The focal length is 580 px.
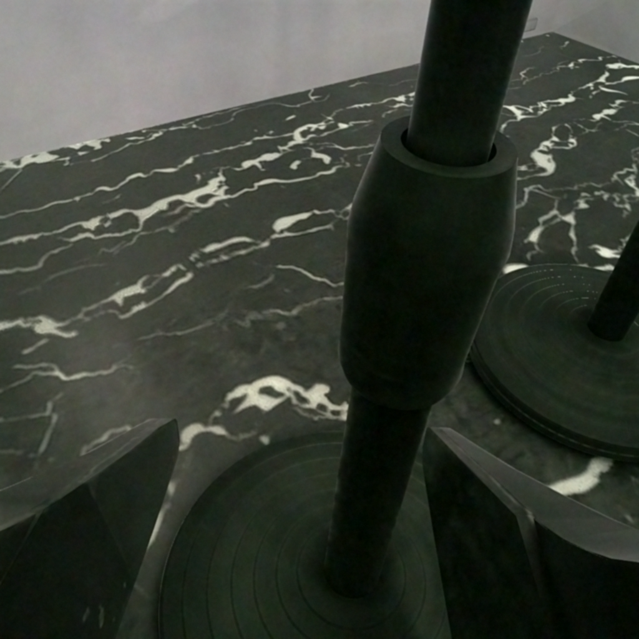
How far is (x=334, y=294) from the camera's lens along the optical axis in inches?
11.37

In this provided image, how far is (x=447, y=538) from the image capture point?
0.127m

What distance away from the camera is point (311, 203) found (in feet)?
1.140

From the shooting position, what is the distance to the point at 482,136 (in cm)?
7.3

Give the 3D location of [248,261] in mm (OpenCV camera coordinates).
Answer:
(-37, -30, 305)

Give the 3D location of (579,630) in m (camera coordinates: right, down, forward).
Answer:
(0.033, 0.039, 0.073)

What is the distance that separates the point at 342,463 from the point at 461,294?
2.33 inches

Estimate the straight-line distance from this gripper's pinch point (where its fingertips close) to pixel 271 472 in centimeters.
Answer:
6.3

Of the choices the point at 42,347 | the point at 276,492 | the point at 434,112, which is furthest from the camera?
the point at 42,347

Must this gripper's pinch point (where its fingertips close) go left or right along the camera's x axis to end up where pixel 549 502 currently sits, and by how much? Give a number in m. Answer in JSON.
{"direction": "right", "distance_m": 0.042}

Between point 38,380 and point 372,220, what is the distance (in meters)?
0.207

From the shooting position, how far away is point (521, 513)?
0.089 metres

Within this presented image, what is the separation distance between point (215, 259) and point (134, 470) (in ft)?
0.645

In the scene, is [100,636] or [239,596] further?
[239,596]

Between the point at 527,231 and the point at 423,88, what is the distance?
0.940ft

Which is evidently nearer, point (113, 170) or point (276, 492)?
point (276, 492)

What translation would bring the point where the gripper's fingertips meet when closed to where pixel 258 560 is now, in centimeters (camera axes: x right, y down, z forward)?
(-1.4, 4.7, 3.0)

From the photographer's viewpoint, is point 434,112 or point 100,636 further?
point 100,636

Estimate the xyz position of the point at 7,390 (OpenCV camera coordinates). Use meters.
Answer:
(-0.127, 0.029, 0.237)

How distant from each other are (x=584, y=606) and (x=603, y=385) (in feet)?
0.588

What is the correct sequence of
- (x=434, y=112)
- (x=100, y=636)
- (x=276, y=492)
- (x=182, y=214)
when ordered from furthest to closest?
(x=182, y=214)
(x=276, y=492)
(x=100, y=636)
(x=434, y=112)

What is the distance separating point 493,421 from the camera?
0.236 metres

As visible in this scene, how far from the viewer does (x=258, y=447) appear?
222 millimetres

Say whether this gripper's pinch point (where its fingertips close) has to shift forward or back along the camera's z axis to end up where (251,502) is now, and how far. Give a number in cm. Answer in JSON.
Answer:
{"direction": "forward", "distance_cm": 4.6}

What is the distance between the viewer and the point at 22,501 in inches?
3.45

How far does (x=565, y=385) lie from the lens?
232mm

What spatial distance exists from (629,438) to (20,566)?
21.0cm
